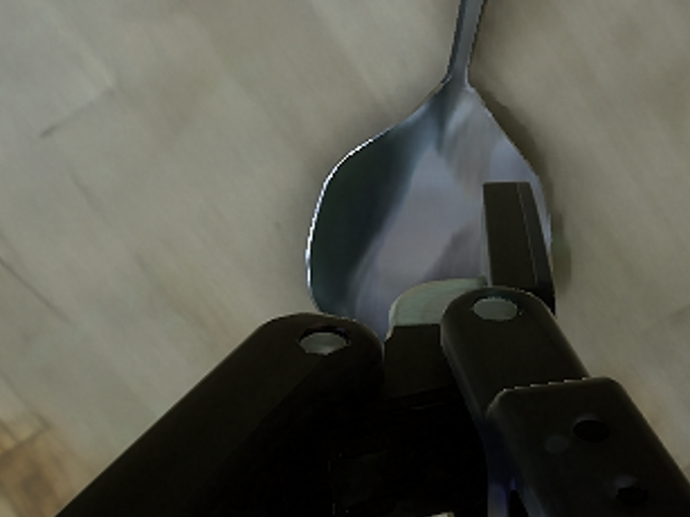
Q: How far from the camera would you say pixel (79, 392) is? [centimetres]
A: I'd estimate 30.3 centimetres.
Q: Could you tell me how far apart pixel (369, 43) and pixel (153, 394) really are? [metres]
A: Roughly 0.105 metres.
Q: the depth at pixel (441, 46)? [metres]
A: Its depth is about 0.270 metres.
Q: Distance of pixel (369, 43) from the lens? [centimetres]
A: The depth is 27.0 centimetres.
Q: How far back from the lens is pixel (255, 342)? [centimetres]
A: That's 11.9 centimetres.
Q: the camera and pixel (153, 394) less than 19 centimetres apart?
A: no
